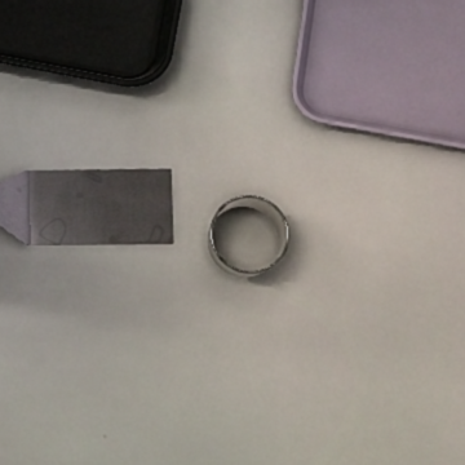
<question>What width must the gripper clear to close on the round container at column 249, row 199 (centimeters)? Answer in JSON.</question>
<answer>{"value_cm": 7.2}</answer>
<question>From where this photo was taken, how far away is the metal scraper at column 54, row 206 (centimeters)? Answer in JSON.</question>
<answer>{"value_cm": 87.9}</answer>
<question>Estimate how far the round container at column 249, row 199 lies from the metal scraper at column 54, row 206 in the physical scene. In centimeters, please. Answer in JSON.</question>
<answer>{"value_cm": 17.4}</answer>
